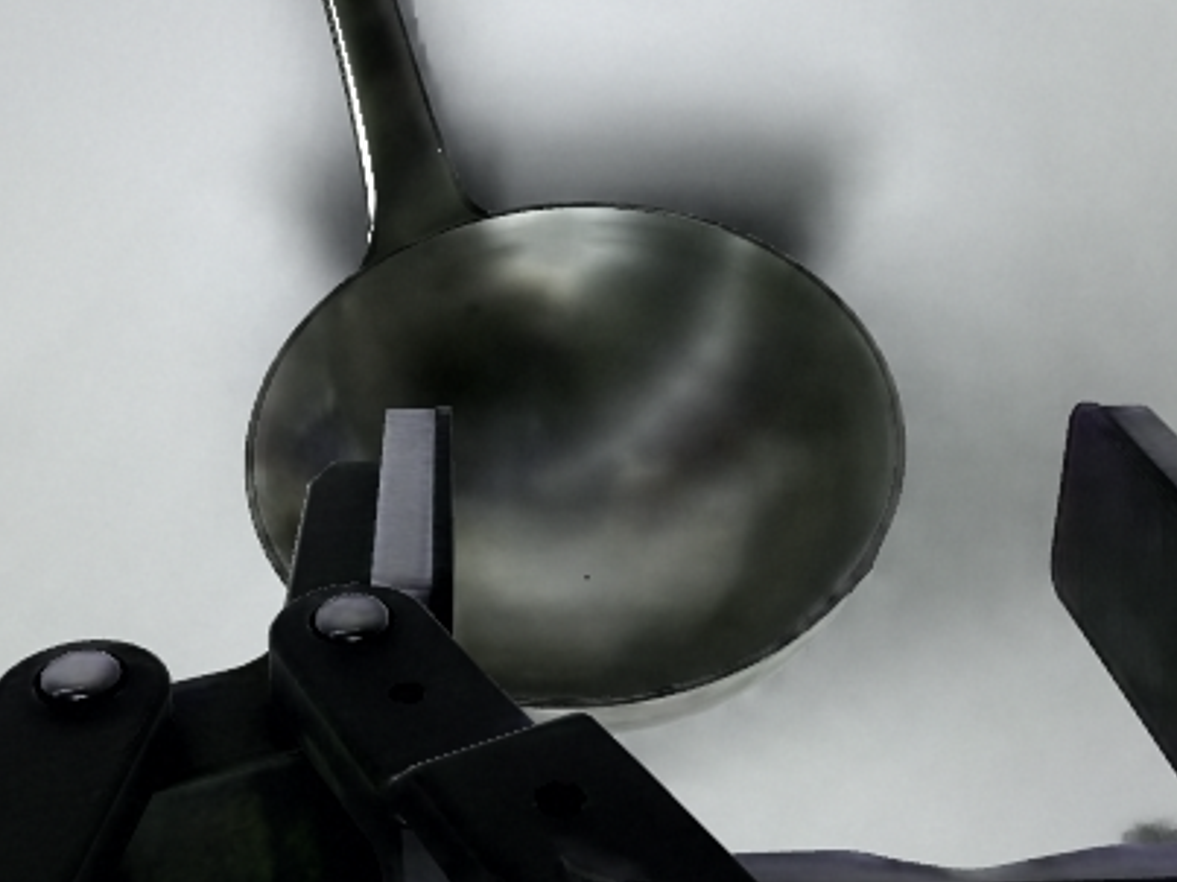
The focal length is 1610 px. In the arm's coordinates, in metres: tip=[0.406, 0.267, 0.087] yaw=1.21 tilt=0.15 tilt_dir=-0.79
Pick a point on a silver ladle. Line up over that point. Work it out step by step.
Silver ladle: at (667, 430)
Going straight down, the gripper lands at: (689, 150)
Error right in the picture ≈ -0.002 m
Error up in the picture ≈ -0.041 m
Picture right, in the arm's axes = (cos(yaw), sin(yaw)) = (cos(1.21), sin(1.21)) = (0.353, 0.936)
Picture up, in the arm's axes = (-sin(yaw), cos(yaw)) = (-0.936, 0.353)
Move = error right × picture right + error up × picture up = -0.002 × (0.353, 0.936) + (-0.041) × (-0.936, 0.353) = (0.038, -0.016) m
New position = tip + move = (0.406, 0.267) + (0.038, -0.016) = (0.444, 0.251) m
Length of the move = √(0.038² + (-0.016)²) = 0.041 m
Lined up before the move (within 0.02 m)? 0.041 ≥ 0.02, so no
